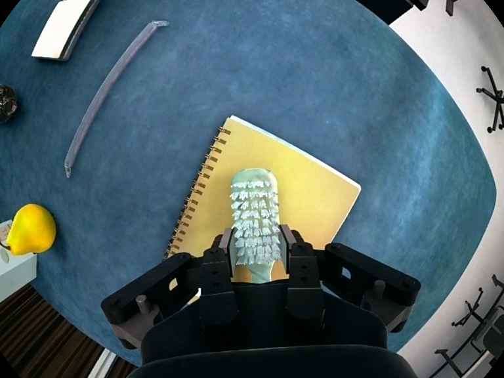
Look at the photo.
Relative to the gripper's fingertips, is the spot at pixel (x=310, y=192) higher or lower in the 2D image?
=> Higher
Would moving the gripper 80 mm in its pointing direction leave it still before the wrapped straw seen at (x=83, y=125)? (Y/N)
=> N
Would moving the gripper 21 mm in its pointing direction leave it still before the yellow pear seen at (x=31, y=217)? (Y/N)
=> N
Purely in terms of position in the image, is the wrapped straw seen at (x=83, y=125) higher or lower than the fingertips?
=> Higher
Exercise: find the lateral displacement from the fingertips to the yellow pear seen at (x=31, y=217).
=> Left: 0.294 m
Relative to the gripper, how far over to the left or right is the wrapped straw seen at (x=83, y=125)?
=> Left: 0.193 m
